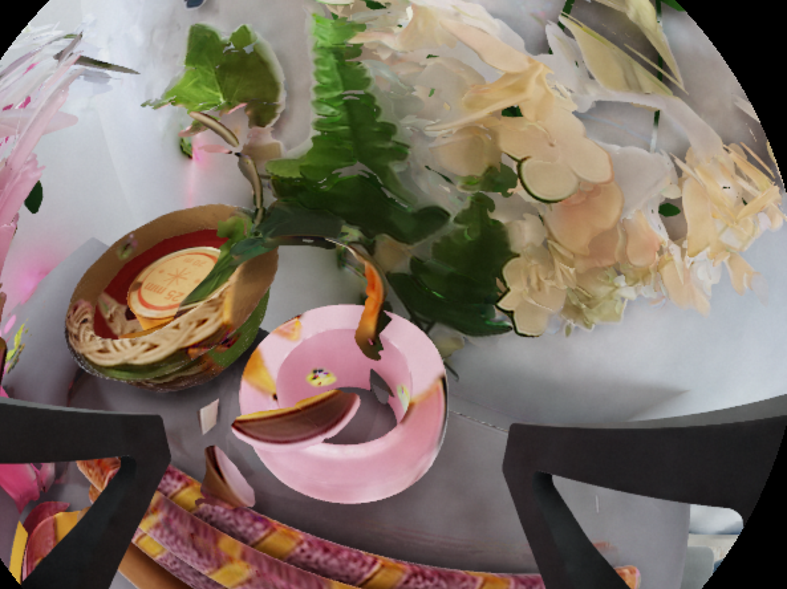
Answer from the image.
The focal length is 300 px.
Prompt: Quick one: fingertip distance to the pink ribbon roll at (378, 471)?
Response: 2.1 cm

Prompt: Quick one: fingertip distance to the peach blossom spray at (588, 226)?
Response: 12.1 cm

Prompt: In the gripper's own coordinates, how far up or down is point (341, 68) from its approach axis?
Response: 13.2 cm up

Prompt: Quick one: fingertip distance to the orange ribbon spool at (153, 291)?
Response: 12.9 cm

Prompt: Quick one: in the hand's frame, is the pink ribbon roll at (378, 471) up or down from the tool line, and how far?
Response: 1.2 cm down

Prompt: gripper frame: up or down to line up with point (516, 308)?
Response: up

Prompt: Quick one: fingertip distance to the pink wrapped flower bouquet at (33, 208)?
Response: 16.7 cm

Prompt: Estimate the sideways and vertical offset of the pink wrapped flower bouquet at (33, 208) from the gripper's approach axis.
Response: 14.5 cm left / 8.1 cm up

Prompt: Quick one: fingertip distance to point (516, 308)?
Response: 10.7 cm

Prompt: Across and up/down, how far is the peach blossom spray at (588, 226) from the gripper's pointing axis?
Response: 9.7 cm right / 6.5 cm up

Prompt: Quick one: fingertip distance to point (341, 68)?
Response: 13.9 cm

